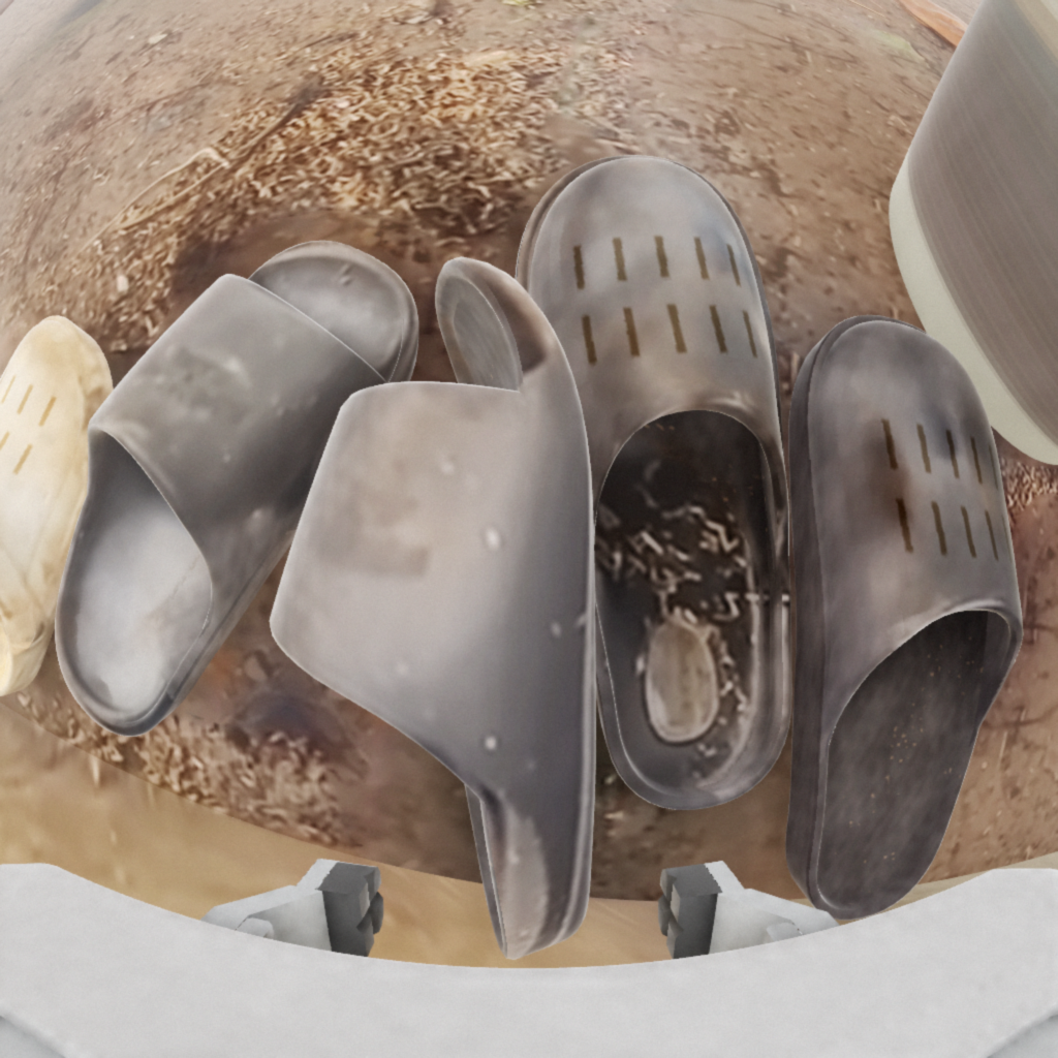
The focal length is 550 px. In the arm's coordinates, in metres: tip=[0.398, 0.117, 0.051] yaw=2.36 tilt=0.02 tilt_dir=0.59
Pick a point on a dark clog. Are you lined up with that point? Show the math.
Dark clog: at (878, 786)
Going straight down, the gripper lands at: (522, 848)
Offset right in the image ≈ 0.170 m
Offset up in the image ≈ -0.028 m, after correcting for the viewing angle (in raw pixels, the point is above the landing spot)
Image right, in the arm's axes = (cos(yaw), sin(yaw)) = (cos(2.36), sin(2.36)) = (-0.710, 0.704)
Image up, in the arm's axes = (-sin(yaw), cos(yaw)) = (-0.704, -0.710)
Move = offset right * image right + offset up * image up = 0.170 * (-0.710, 0.704) + (-0.028) * (-0.704, -0.710) = (-0.101, 0.140) m
Target = tip + move = (0.398, 0.117) + (-0.101, 0.140) = (0.297, 0.257) m
Distance to move = sqrt((-0.101)^2 + 0.140^2) = 0.173 m
Lined up (within 0.02 m)? 0.173 >= 0.02, so no
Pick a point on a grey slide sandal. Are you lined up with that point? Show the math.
Grey slide sandal: at (473, 487)
Going straight down, the gripper lands at: (522, 848)
Offset right in the image ≈ -0.012 m
Offset up in the image ≈ 0.098 m
Image right, in the arm's axes = (cos(yaw), sin(yaw)) = (cos(2.36), sin(2.36)) = (-0.710, 0.704)
Image up, in the arm's axes = (-sin(yaw), cos(yaw)) = (-0.704, -0.710)
Move = offset right * image right + offset up * image up = -0.012 * (-0.710, 0.704) + 0.098 * (-0.704, -0.710) = (-0.060, -0.078) m
Target = tip + move = (0.398, 0.117) + (-0.060, -0.078) = (0.338, 0.039) m
Distance to move = sqrt((-0.060)^2 + (-0.078)^2) = 0.098 m
Lined up (within 0.02 m)? 0.098 >= 0.02, so no
